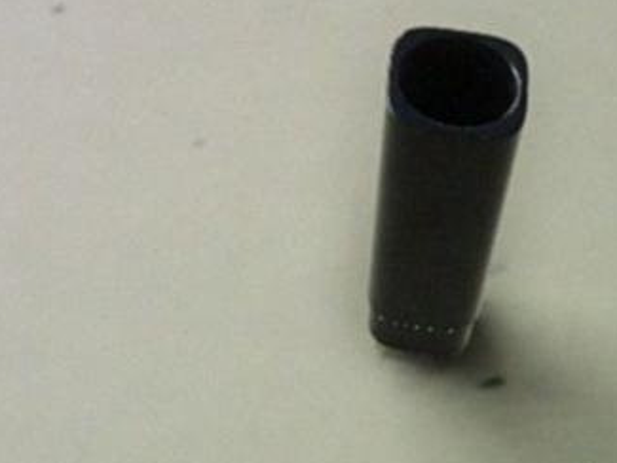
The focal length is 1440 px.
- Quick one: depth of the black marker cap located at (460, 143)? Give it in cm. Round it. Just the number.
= 11
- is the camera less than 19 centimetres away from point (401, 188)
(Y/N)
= Y
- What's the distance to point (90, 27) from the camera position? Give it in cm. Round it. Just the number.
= 16
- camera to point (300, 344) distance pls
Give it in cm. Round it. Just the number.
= 13
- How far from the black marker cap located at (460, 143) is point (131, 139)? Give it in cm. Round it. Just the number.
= 5
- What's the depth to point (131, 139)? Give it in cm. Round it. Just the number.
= 15
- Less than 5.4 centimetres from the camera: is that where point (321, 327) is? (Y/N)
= N
